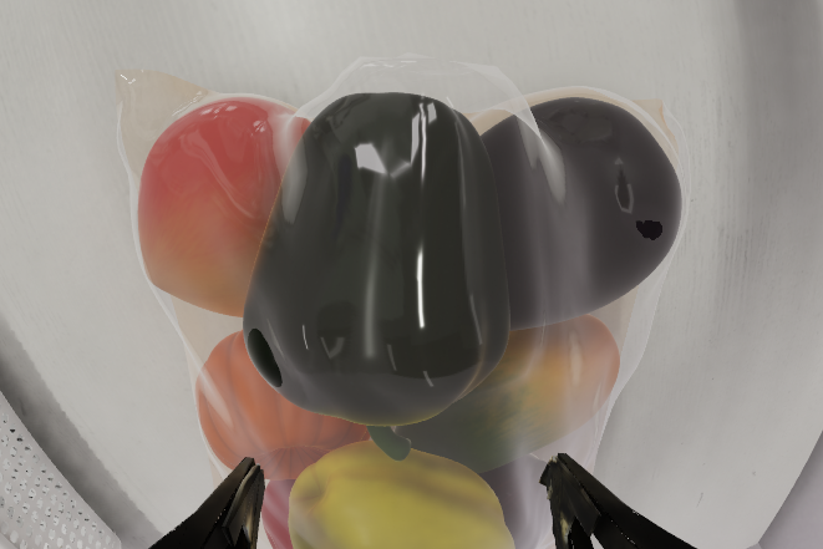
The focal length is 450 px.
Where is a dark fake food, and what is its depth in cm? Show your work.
Location: (258, 344)
Edges: (249, 332), (277, 386)
Apparent size = √((277 − 249)² + (386 − 332)²) = 61 px
Real size ≈ 1.4 cm
Distance = focal length × real size / apparent size = 450 × 1.4 / 61 = 10.3 cm
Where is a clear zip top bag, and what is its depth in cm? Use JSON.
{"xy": [479, 252], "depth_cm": 7.3}
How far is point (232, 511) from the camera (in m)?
0.098
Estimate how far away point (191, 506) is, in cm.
30.5
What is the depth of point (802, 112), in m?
0.145
